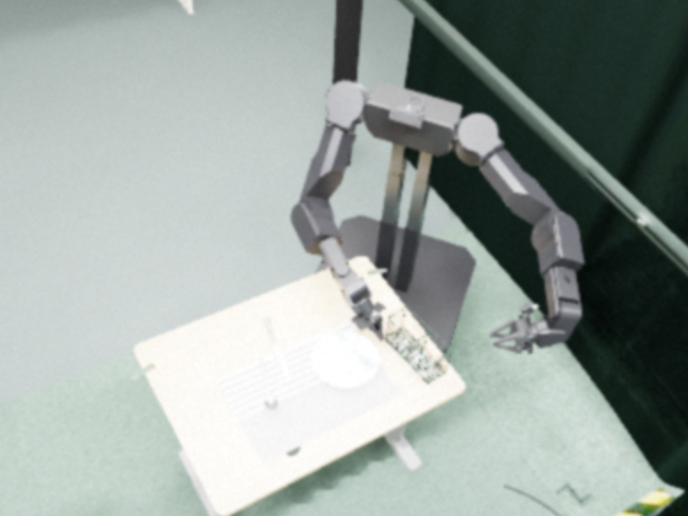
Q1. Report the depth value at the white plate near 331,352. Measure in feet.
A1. 6.7

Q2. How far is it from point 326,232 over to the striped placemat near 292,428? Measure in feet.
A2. 2.0

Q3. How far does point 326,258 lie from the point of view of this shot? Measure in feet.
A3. 6.7

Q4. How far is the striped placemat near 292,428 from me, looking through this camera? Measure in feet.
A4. 6.1

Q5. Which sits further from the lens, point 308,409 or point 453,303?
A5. point 453,303

